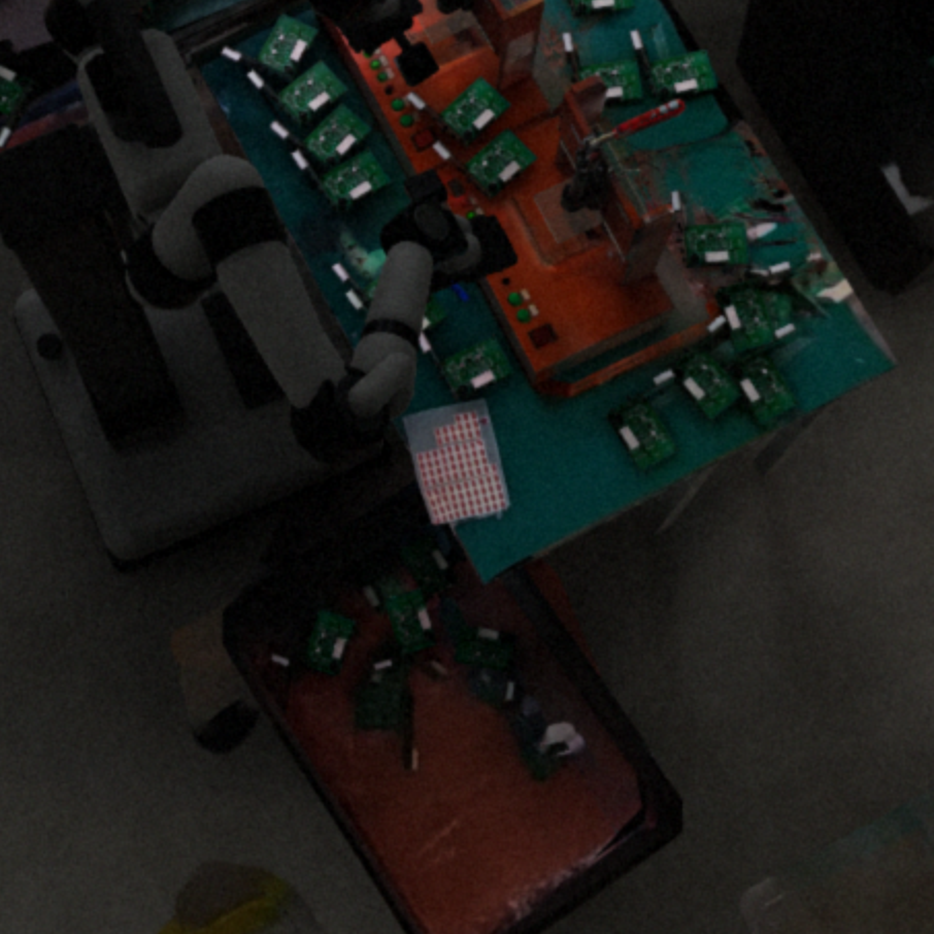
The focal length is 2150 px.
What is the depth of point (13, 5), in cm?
287.5
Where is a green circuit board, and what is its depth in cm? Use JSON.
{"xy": [481, 114], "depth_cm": 281.7}
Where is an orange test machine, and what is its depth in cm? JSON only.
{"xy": [551, 225], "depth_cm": 266.6}
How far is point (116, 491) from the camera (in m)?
3.375
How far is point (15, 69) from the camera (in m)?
2.937
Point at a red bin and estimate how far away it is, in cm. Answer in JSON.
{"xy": [427, 784], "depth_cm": 317.3}
